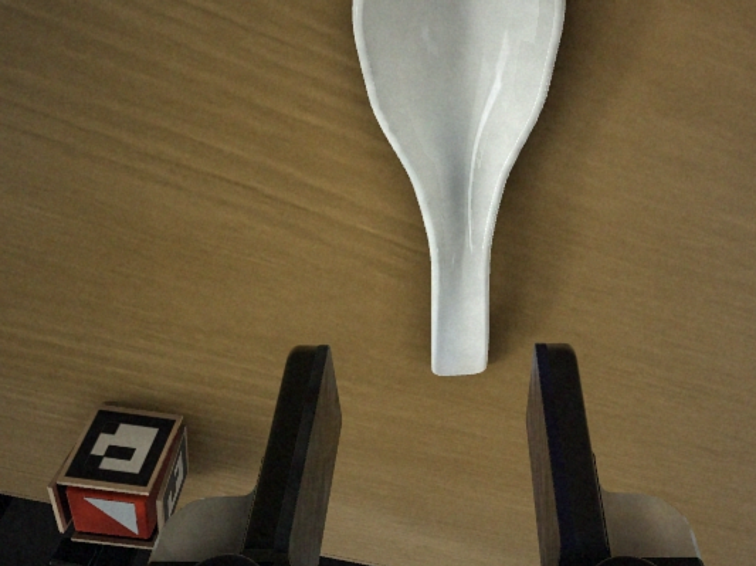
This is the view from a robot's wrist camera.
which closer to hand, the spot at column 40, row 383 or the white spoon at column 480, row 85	the white spoon
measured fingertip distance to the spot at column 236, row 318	9.6 cm
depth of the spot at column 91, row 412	22.3 cm
